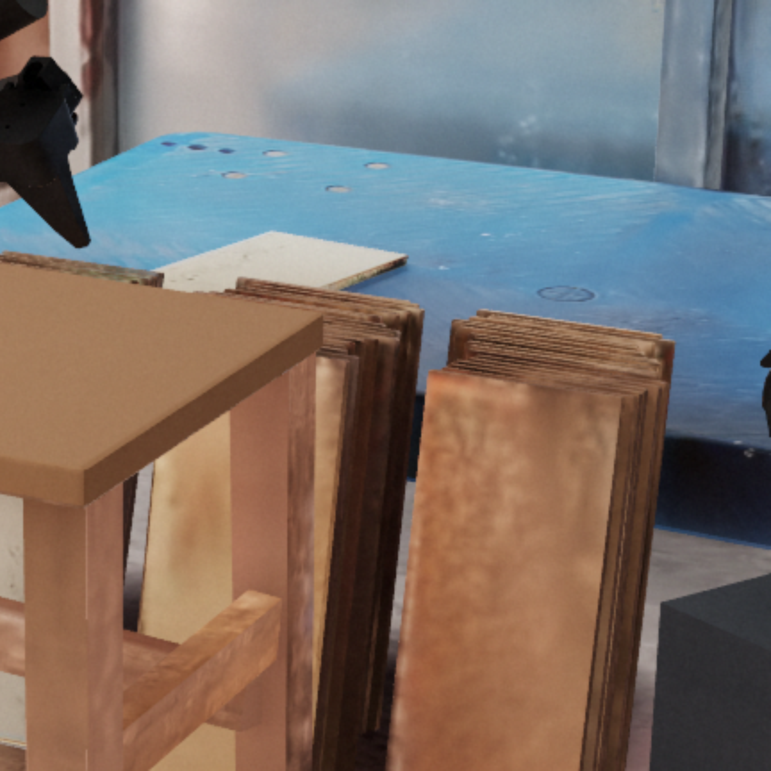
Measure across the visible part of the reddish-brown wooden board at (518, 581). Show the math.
Real span ≈ 11.0 cm
Edge pixels: (407, 569), (603, 591)
Span in the image = sqrt((603 - 407)^2 + (591 - 569)^2) = 197 px
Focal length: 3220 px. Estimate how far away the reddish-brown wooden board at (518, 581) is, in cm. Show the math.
Distance = focal length * real span / span in the image = 3220 * 11.0 / 197 = 179.8 cm
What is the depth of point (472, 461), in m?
1.74
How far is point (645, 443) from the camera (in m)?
1.72
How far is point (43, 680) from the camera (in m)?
1.47
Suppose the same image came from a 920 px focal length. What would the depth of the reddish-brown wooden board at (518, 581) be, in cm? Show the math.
Distance = focal length * real span / span in the image = 920 * 11.0 / 197 = 51.4 cm
